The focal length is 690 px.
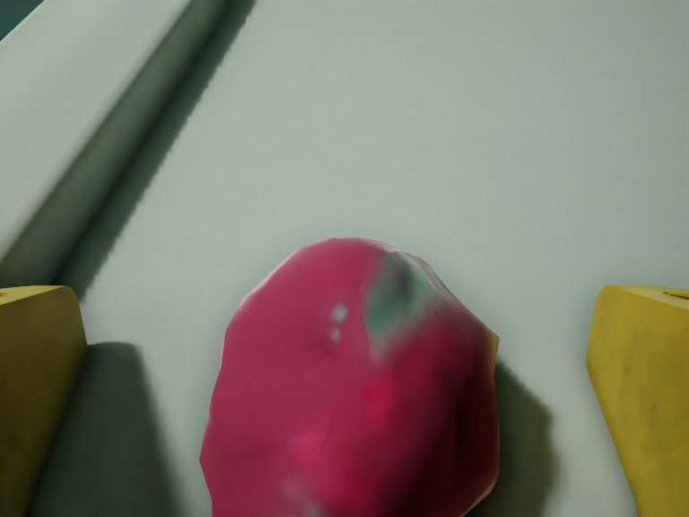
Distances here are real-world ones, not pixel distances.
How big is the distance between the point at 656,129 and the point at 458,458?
9.5 centimetres

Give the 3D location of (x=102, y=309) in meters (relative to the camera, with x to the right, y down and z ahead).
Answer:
(-0.035, 0.007, 0.100)

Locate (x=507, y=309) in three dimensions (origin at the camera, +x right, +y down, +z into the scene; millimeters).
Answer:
(24, 8, 103)

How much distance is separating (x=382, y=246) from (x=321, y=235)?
0.038 m

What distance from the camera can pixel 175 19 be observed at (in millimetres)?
141

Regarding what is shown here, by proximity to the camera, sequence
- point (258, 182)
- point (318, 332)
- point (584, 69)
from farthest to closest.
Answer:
1. point (584, 69)
2. point (258, 182)
3. point (318, 332)

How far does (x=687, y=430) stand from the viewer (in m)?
0.069

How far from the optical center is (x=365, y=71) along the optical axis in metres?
0.150

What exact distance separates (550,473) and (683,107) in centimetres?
9.4

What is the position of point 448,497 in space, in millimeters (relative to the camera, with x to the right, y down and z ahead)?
(10, 24, 70)

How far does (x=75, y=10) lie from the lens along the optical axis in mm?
139

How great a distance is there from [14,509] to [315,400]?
37 millimetres

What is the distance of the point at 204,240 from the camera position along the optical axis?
111 millimetres

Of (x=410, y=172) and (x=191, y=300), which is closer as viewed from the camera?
(x=191, y=300)

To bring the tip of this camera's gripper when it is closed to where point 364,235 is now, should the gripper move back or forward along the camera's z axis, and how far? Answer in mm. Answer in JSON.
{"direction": "forward", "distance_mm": 19}

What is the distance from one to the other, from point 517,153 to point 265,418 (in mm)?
84

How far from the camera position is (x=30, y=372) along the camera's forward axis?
0.260 feet

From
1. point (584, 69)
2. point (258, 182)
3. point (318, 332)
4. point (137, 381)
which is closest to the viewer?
point (318, 332)

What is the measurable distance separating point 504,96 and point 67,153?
87 millimetres

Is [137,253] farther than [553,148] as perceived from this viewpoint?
No

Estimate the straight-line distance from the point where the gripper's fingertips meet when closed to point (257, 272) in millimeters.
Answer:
19

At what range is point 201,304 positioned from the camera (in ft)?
0.332

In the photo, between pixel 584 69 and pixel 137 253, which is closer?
pixel 137 253

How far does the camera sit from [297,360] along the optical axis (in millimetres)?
70

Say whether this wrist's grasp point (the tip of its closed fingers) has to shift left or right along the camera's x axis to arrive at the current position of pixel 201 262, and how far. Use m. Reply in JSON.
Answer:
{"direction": "left", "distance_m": 0.021}

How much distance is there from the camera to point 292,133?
13.3 cm

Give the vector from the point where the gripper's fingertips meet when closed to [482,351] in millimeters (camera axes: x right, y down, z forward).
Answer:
(16, 1, -17)
